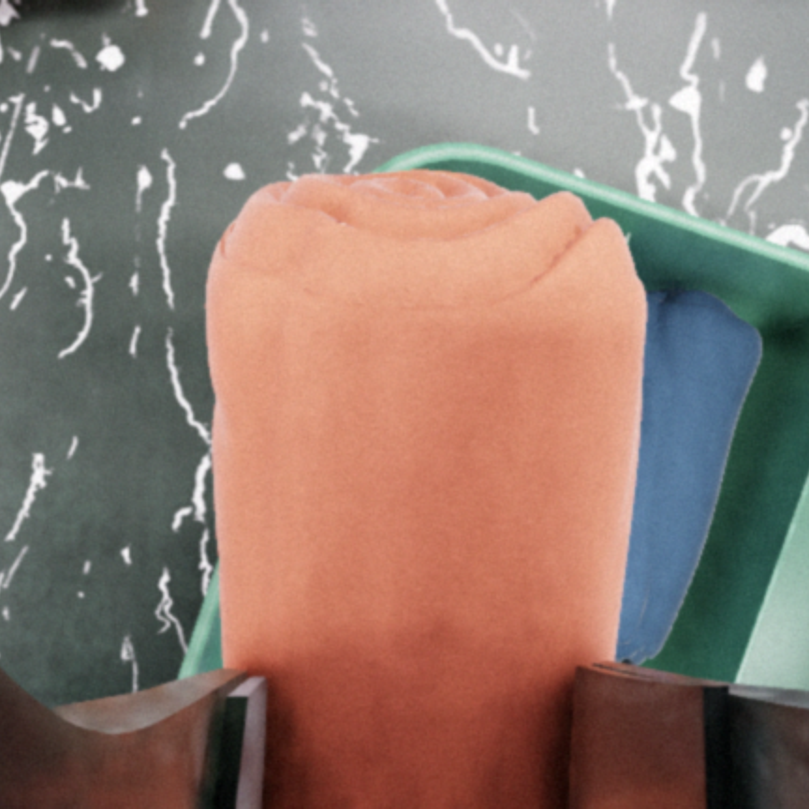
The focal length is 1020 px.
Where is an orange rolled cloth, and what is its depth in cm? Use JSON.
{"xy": [446, 442], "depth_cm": 9.4}
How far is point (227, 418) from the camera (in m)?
0.105
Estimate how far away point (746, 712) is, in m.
0.069
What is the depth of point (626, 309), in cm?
9.8
